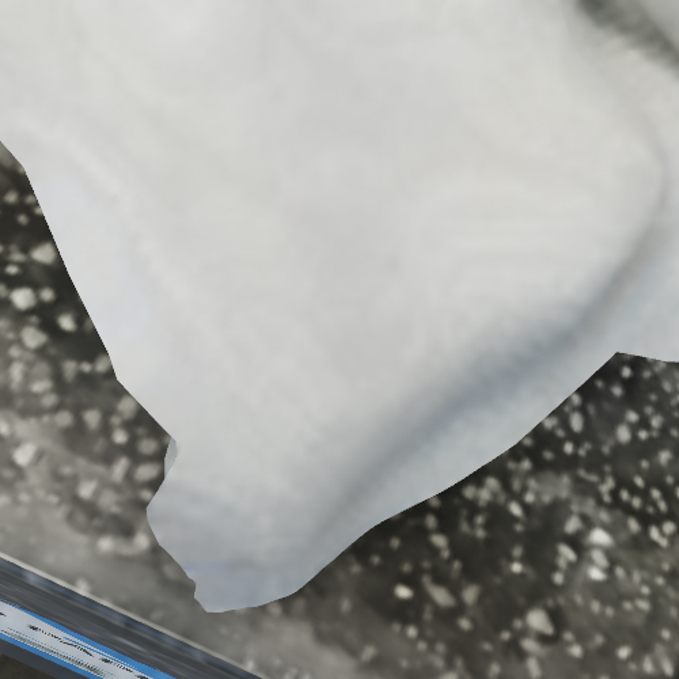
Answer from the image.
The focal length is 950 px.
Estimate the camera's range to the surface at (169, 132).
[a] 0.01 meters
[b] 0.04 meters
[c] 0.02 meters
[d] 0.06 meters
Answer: [d] 0.06 meters
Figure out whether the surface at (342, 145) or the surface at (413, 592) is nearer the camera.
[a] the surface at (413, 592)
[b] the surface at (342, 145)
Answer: [b] the surface at (342, 145)
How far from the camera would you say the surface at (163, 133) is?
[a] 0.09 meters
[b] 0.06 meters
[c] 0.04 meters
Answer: [b] 0.06 meters
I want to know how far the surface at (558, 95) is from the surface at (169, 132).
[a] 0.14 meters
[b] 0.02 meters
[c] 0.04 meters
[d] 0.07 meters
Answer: [c] 0.04 meters
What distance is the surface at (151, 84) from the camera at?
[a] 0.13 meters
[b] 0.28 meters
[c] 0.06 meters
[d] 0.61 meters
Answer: [c] 0.06 meters
